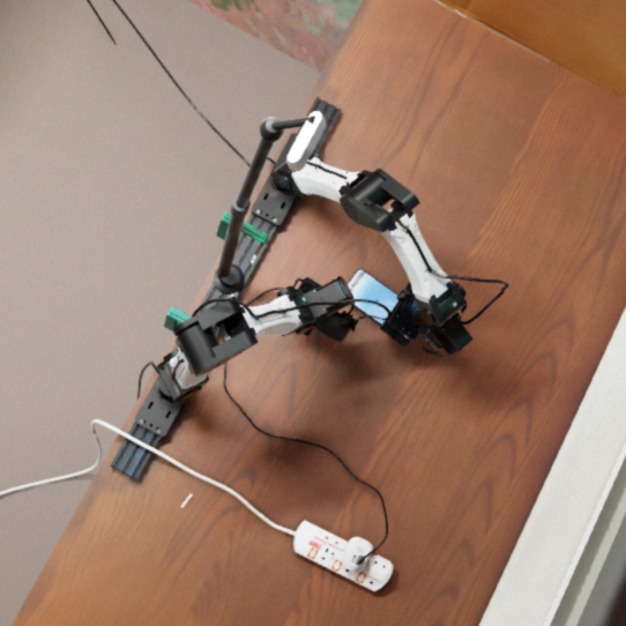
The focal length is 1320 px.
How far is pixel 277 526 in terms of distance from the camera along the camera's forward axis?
2633 millimetres

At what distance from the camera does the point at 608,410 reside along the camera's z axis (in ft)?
8.534

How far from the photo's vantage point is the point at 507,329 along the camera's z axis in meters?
2.804

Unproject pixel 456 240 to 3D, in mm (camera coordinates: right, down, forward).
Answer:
(307, -154, 2828)

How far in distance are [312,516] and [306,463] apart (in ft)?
0.352

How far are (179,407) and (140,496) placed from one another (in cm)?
19.3

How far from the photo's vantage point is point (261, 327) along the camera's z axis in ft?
7.567

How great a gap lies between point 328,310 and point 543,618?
2.250 ft

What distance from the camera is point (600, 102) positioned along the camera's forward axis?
2.949 m

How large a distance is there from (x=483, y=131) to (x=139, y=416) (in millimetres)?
977

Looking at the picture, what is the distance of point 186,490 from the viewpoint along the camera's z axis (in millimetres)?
2628

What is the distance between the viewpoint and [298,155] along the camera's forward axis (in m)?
1.835

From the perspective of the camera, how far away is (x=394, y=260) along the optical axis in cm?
279.7

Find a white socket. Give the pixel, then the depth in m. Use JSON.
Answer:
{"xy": [326, 543], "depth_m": 2.622}

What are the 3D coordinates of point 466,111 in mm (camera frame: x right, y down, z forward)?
(334, -440, 2894)
